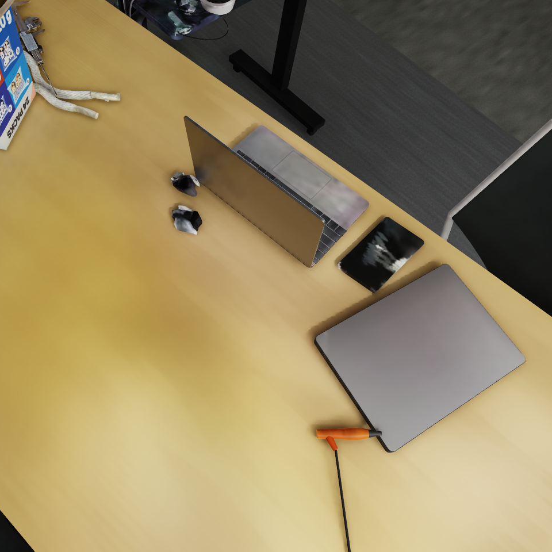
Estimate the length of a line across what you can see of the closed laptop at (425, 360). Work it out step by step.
Real size ≈ 23.6 cm
Edge pixels: (384, 297), (457, 408)
Apparent size = √((457 − 384)² + (408 − 297)²) = 133 px
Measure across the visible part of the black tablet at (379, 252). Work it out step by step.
Real size ≈ 9.5 cm
Edge pixels: (364, 238), (397, 270)
Apparent size = √((397 − 364)² + (270 − 238)²) = 46 px
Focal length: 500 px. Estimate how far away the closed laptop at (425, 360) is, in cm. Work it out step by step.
Distance from the camera = focal length × real size ÷ apparent size = 500 × 23.6 ÷ 133 = 88.7 cm
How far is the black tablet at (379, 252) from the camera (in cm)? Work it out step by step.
Distance from the camera = focal length × real size ÷ apparent size = 500 × 9.5 ÷ 46 = 103.3 cm
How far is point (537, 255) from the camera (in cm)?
114.6
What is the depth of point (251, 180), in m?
0.867
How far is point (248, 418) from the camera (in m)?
0.868
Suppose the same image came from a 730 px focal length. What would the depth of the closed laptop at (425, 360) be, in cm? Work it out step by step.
Distance from the camera = focal length × real size ÷ apparent size = 730 × 23.6 ÷ 133 = 129.5 cm
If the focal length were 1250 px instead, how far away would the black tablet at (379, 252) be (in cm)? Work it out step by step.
Distance from the camera = focal length × real size ÷ apparent size = 1250 × 9.5 ÷ 46 = 258.2 cm
